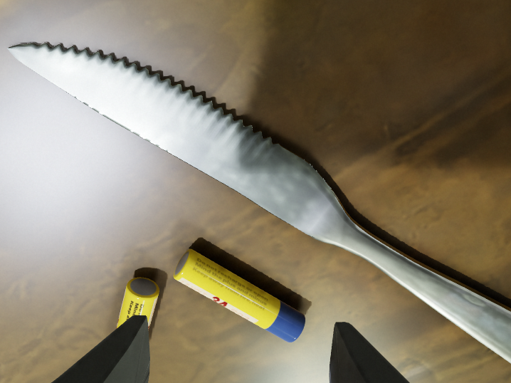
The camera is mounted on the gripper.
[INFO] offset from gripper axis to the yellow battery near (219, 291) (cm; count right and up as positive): -0.7, -2.2
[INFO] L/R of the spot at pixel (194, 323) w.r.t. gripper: left
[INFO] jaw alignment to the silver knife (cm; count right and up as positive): 0.6, 1.4
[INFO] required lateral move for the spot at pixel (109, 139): left
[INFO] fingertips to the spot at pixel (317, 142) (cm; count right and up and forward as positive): 2.0, 2.2, 5.7
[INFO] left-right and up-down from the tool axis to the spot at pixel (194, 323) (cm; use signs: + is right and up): -1.7, -4.2
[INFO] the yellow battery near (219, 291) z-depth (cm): 16.7
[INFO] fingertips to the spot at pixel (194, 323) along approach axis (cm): 5.6
